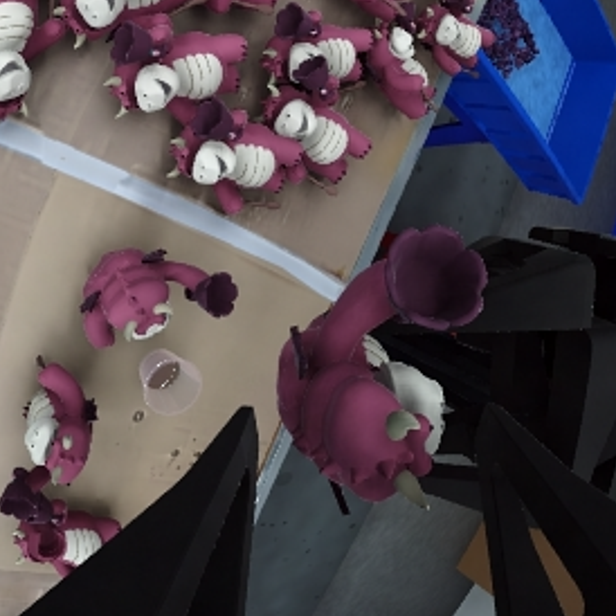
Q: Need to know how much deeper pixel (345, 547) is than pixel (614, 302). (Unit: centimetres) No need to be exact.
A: 167 cm farther.
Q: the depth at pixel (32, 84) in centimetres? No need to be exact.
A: About 21 cm.
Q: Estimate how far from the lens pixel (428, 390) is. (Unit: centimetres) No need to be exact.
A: Looks like 11 cm.
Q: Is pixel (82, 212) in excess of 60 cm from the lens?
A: No
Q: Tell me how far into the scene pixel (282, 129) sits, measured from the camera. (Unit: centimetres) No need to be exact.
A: Around 27 cm.
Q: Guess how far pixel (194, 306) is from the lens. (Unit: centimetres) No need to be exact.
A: That's 31 cm.
